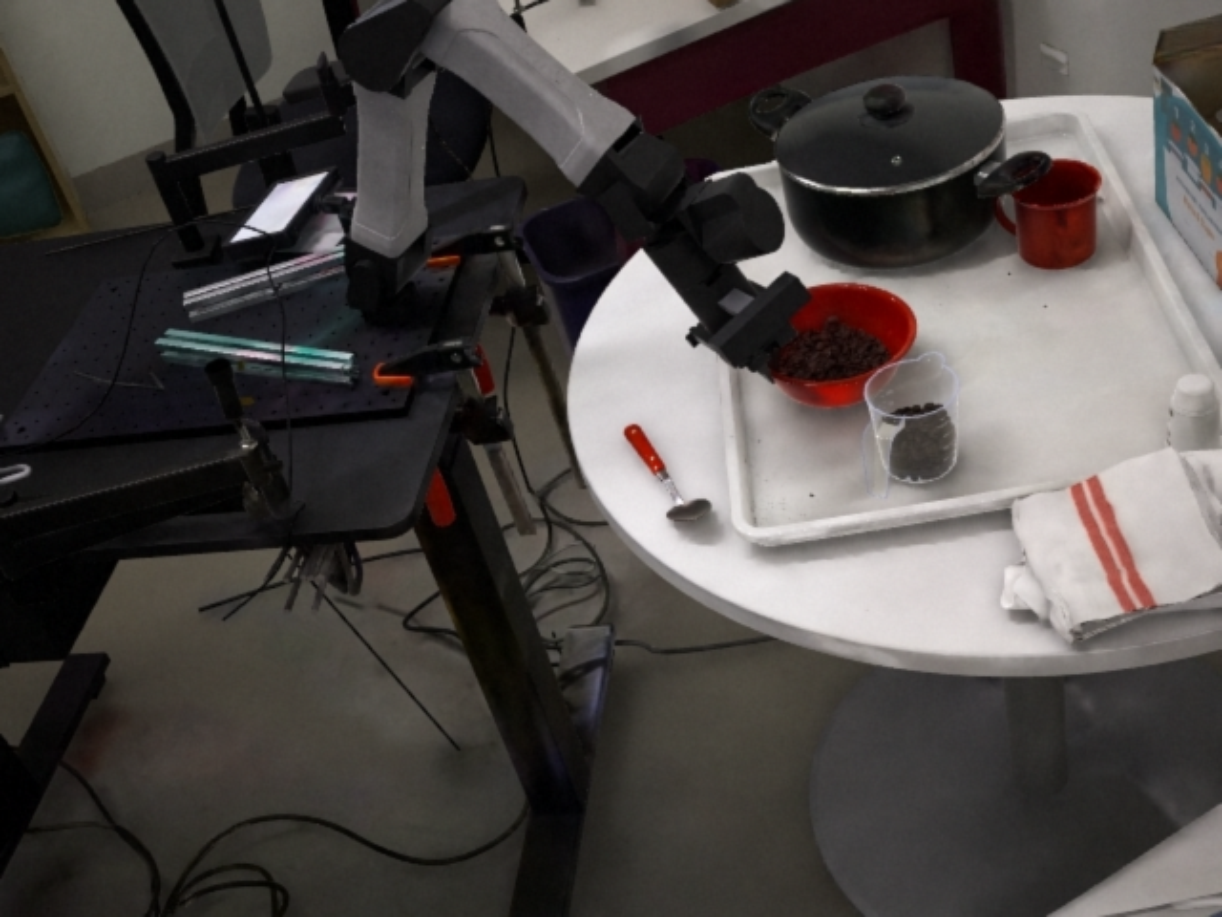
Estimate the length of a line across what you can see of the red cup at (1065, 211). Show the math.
Real size ≈ 9.5 cm
Edge pixels: (1017, 244), (1097, 191)
Size in pixels = √((1097 - 1017)² + (244 - 191)²) = 96 px
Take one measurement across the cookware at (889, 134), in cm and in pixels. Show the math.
Real size ≈ 24.4 cm
Edge pixels: (775, 157), (1004, 111)
Size in pixels = √((1004 - 775)² + (157 - 111)²) = 234 px
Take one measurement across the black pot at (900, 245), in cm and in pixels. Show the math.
Real size ≈ 25.7 cm
Edge pixels: (794, 227), (1027, 186)
Size in pixels = √((1027 - 794)² + (227 - 186)²) = 237 px
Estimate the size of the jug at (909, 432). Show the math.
Real size ≈ 11.0 cm
Edge pixels: (907, 481), (913, 359)
Size in pixels = √((913 - 907)² + (481 - 359)²) = 122 px
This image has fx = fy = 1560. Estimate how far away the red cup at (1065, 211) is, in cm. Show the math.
Depth = focal length × real size / size in pixels = 1560 × 9.5 / 96 = 154.4 cm
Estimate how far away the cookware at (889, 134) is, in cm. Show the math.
Depth = focal length × real size / size in pixels = 1560 × 24.4 / 234 = 162.7 cm
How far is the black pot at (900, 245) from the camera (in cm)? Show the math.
Depth = focal length × real size / size in pixels = 1560 × 25.7 / 237 = 169.2 cm
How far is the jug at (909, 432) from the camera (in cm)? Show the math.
Depth = focal length × real size / size in pixels = 1560 × 11.0 / 122 = 140.7 cm
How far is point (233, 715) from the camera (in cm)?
246.0
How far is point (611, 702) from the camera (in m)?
2.311
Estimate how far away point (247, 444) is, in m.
1.313
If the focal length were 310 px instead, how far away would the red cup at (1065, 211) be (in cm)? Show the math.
Depth = focal length × real size / size in pixels = 310 × 9.5 / 96 = 30.7 cm
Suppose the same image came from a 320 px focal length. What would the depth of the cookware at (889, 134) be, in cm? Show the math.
Depth = focal length × real size / size in pixels = 320 × 24.4 / 234 = 33.4 cm
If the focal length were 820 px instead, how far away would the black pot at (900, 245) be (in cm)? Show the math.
Depth = focal length × real size / size in pixels = 820 × 25.7 / 237 = 88.9 cm
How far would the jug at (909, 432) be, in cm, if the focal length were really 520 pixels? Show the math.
Depth = focal length × real size / size in pixels = 520 × 11.0 / 122 = 46.9 cm
